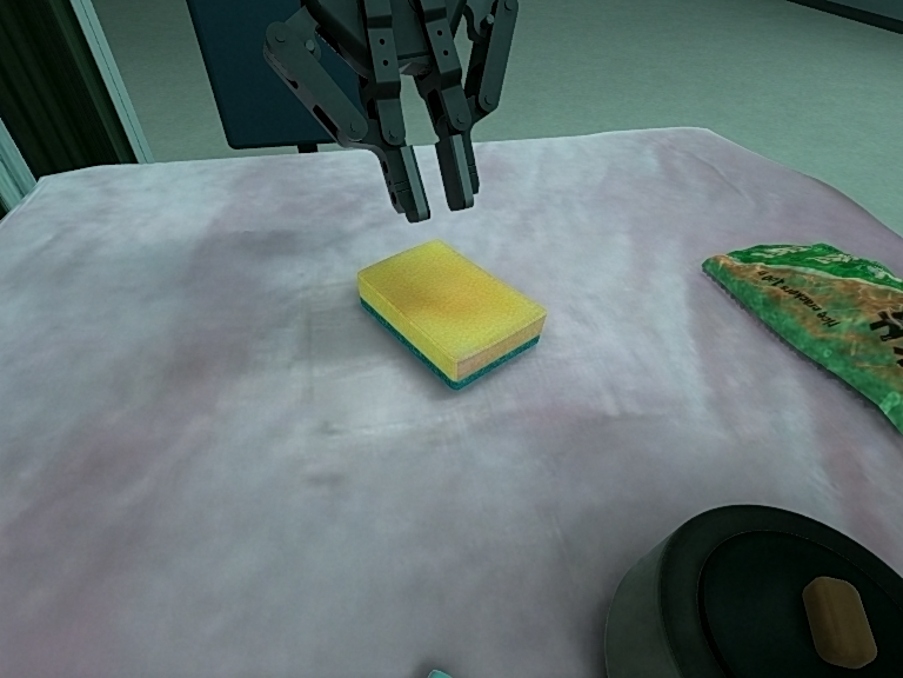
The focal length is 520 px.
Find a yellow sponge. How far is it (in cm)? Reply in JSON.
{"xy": [466, 313], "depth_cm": 30.2}
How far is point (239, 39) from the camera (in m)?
1.182
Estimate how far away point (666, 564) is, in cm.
16.6
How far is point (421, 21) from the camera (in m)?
0.248
